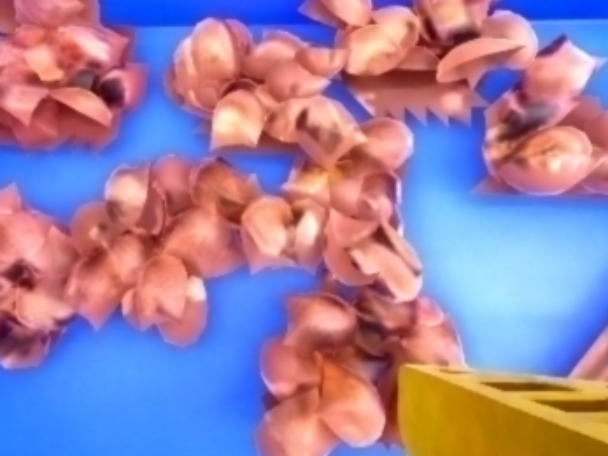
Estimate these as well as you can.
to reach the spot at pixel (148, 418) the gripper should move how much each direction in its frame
left 1.3 in / down 3.0 in / forward 3.9 in
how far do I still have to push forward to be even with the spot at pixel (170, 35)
6.6 in
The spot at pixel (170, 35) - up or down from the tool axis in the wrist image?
up
